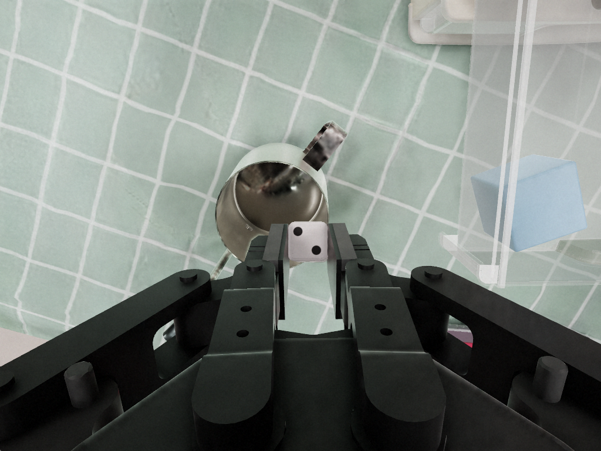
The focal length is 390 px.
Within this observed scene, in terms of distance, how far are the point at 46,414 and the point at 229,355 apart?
0.039 m

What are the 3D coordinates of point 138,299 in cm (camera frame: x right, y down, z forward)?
(-4.2, 1.9, 10.0)

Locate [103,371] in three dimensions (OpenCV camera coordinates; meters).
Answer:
(-0.042, 0.031, 0.084)

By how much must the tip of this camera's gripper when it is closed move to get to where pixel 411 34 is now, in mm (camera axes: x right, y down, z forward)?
(70, -136, 102)

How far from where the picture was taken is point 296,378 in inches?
2.92

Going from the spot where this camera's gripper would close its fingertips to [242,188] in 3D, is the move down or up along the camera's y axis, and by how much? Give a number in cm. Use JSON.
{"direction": "up", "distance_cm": 3.8}

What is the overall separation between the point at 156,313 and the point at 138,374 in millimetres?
15

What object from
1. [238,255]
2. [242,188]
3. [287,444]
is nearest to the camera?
[287,444]

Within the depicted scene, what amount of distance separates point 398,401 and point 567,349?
1.78 inches

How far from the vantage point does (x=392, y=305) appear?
0.284 feet

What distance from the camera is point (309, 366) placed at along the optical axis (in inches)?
3.04

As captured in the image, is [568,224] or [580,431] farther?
[568,224]

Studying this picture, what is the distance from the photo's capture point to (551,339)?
8.2 cm

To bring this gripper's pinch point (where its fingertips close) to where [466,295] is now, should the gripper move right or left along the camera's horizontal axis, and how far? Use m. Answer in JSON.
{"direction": "right", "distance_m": 0.039}

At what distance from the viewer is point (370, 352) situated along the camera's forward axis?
69mm

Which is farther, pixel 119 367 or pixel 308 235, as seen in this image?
pixel 308 235

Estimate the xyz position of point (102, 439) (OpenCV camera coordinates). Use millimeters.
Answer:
(-31, 34, 62)

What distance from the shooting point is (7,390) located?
0.233 ft

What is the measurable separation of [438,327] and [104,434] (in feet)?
0.276

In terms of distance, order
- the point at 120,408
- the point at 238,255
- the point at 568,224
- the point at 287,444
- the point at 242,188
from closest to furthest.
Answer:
the point at 287,444
the point at 120,408
the point at 568,224
the point at 238,255
the point at 242,188

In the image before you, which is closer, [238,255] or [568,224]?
[568,224]

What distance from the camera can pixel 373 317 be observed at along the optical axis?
82 mm

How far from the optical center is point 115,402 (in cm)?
7.9

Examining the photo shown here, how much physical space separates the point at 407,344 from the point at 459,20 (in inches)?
7.54

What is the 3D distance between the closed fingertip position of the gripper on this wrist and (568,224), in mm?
131

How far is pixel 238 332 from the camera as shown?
7.9 cm

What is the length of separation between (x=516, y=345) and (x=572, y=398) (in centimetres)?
1.3
